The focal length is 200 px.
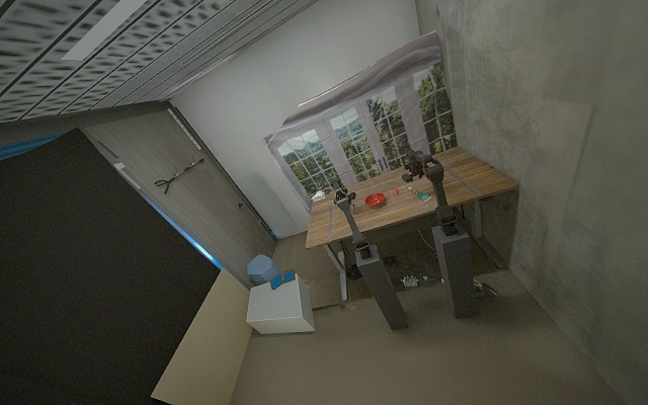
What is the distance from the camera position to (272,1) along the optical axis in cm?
136.4

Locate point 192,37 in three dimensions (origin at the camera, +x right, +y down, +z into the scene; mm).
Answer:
(-861, -1081, 1295)

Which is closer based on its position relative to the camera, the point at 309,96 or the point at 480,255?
the point at 480,255

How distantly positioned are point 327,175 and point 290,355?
174.7 centimetres

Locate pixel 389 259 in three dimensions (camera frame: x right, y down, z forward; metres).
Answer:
(0.717, 0.628, 2.163)

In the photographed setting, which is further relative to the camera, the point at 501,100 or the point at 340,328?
the point at 340,328

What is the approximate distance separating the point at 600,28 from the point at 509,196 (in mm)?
946

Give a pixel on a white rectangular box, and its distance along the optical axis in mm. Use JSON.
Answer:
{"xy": [292, 311], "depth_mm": 1869}

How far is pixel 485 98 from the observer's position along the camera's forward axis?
1255mm

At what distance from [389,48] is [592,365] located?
2.685 meters

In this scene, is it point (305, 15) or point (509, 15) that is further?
point (305, 15)

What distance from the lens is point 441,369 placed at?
1342 mm

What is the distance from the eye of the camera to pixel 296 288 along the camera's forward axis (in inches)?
81.61

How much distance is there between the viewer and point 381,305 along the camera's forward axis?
1.448 metres

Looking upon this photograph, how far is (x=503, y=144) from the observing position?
1.224 m

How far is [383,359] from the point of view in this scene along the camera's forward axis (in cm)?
151.7

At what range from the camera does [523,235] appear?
1311 mm

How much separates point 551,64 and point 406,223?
1905 millimetres
